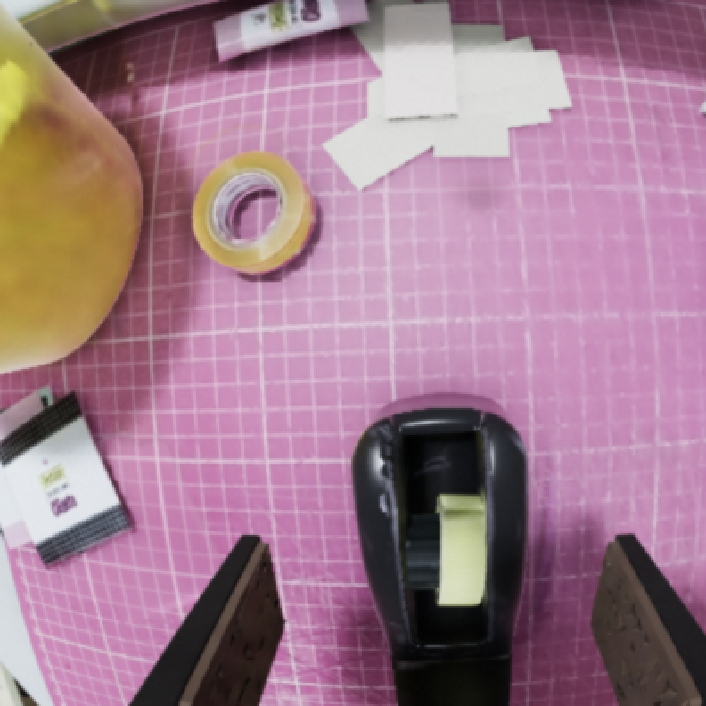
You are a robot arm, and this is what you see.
1. Is the black tape dispenser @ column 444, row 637 less than 1in away from the gripper tips or not?
Options: Yes | No
No
2. Tell me the gap between the fingertips and the yellowish tape roll.
Options: 9in | 15in | 6in | 24in
6in
3. I need the distance between the fingertips and the yellow bucket @ column 4, row 287.
Options: 6in | 3in
6in
4. Which vertical way does the arm shift, in its camera's picture, to aim straight at the spot at column 507, row 197?
Options: down | up
up
5. how much to nudge the hand left or right for the spot at column 507, row 197
Options: 1in left | 1in right
1in right
6. How far must you still advance to be level with the spot at column 507, row 197?
Options: 4in | 7in | 3in
4in
